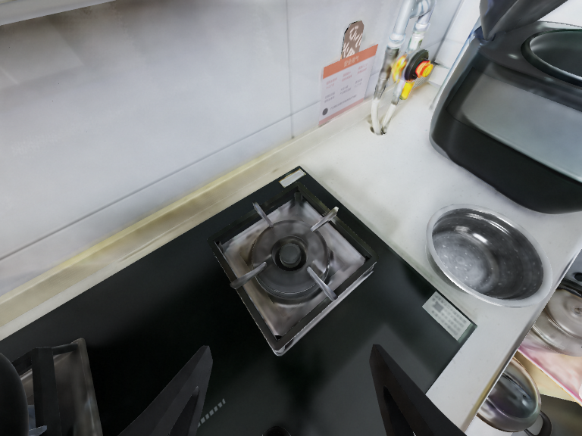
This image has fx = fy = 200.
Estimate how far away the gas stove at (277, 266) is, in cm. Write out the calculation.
Real span ≈ 20.3 cm
Opposite edges: (241, 298), (337, 216)
Span in the image = √((337 - 241)² + (298 - 216)²) = 126 px
Depth = focal length · real span / span in the image = 200 · 20.3 / 126 = 32.2 cm
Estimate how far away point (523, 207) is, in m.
0.431
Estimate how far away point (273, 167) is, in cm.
50.7
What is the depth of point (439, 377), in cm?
29.1
